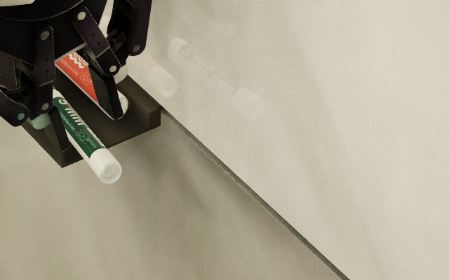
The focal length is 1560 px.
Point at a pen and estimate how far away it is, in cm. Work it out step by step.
Location: (74, 123)
Edges: (72, 144), (90, 130)
Apparent size = √((90 - 72)² + (144 - 130)²) = 23 px
True size ≈ 1.5 cm
Distance = focal length · true size / apparent size = 1560 · 1.5 / 23 = 101.7 cm
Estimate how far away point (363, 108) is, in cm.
85.4
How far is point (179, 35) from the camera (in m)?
1.01
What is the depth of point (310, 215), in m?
0.95
